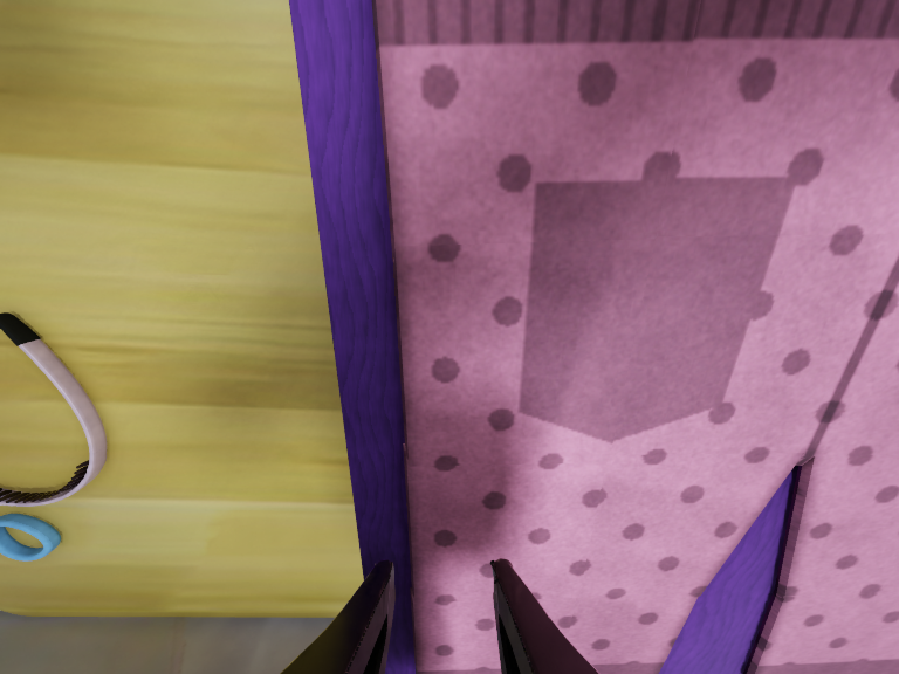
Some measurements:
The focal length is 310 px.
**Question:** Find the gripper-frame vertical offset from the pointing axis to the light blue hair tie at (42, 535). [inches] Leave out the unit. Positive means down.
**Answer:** 3.5

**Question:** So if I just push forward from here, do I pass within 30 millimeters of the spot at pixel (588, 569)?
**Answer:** no

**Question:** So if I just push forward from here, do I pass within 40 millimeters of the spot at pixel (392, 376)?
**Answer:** no

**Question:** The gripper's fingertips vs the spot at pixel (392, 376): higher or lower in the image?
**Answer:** lower

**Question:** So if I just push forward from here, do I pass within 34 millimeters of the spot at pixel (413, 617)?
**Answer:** no

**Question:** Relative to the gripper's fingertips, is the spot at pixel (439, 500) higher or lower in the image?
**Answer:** higher

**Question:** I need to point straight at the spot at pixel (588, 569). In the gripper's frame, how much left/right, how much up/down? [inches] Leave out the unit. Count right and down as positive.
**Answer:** (2.3, 0.8)

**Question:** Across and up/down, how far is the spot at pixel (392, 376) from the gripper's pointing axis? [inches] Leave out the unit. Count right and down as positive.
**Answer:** (-0.6, -2.5)

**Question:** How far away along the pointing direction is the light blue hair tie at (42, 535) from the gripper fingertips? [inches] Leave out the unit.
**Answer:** 4.8

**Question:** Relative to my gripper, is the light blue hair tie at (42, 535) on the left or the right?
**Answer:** left

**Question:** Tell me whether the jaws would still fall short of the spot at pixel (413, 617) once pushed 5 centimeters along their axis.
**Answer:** no

